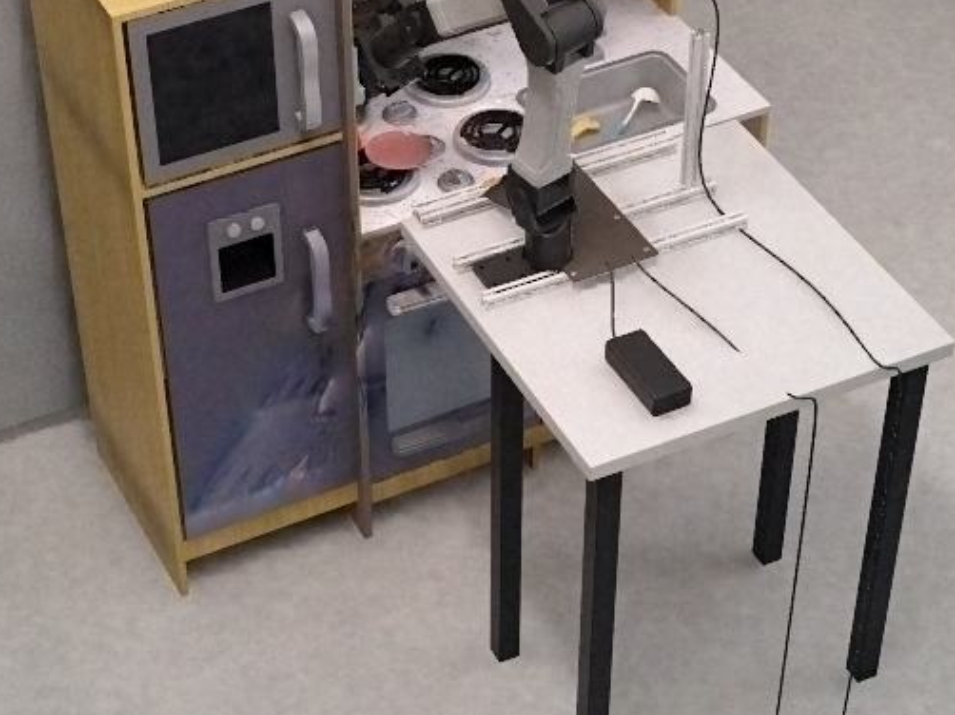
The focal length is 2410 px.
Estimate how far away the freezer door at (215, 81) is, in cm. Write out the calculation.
Physical size ≈ 28.7 cm
Opposite edges: (133, 104), (336, 48)
Size in the image = √((336 − 133)² + (104 − 48)²) = 211 px
Depth = focal length × physical size / size in the image = 2410 × 28.7 / 211 = 327.8 cm
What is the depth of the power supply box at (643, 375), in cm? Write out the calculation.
Physical size ≈ 6.4 cm
Opposite edges: (629, 388), (667, 356)
Size in the image = √((667 − 629)² + (388 − 356)²) = 50 px
Depth = focal length × physical size / size in the image = 2410 × 6.4 / 50 = 308.5 cm
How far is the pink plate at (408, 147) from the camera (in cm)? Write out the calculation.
Physical size ≈ 9.7 cm
Opposite edges: (365, 150), (431, 150)
Size in the image = 431 − 365 = 66 px
Depth = focal length × physical size / size in the image = 2410 × 9.7 / 66 = 354.2 cm
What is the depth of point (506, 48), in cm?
375.3
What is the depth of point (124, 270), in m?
3.387
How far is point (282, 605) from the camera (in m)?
3.715
